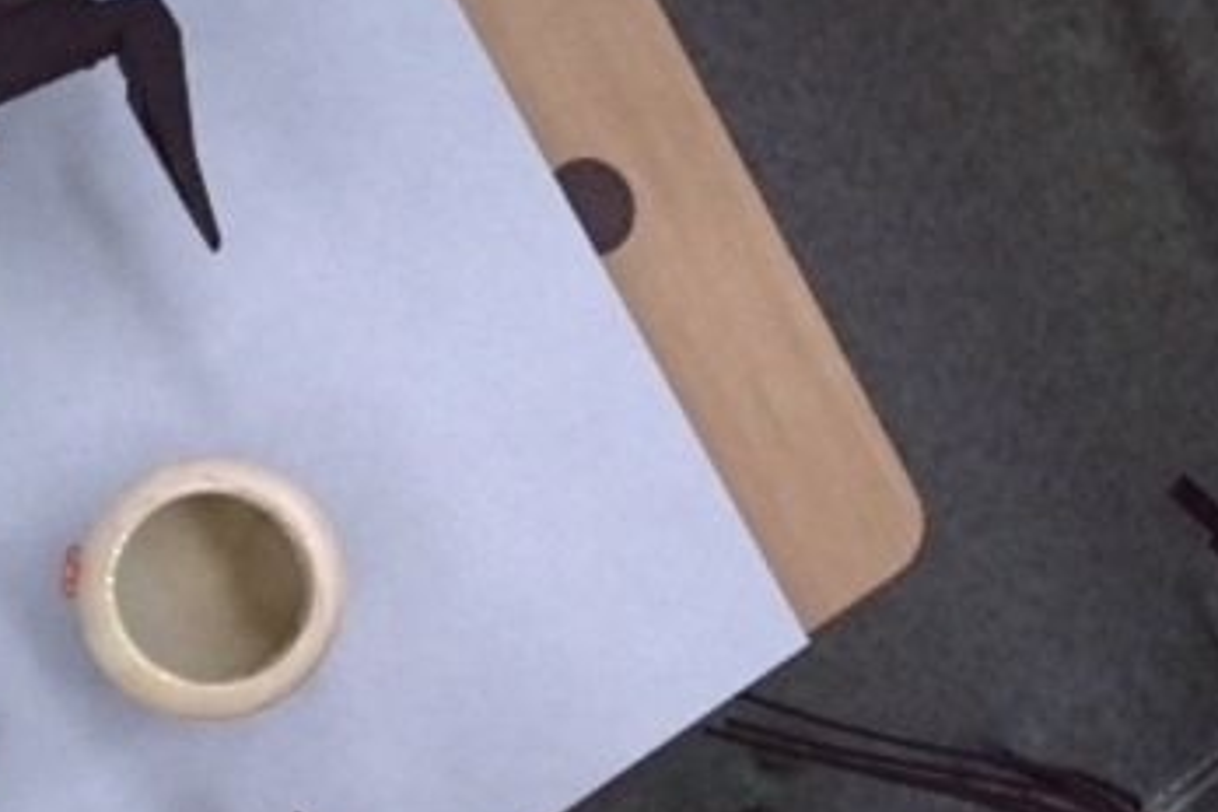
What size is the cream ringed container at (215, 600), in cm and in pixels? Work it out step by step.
Physical span ~ 10.3 cm
Edges: (114, 682), (303, 492)
Apparent span = sqrt((303 - 114)**2 + (682 - 492)**2) = 268 px
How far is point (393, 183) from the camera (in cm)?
62.4
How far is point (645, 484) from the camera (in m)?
0.660
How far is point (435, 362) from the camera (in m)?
0.630
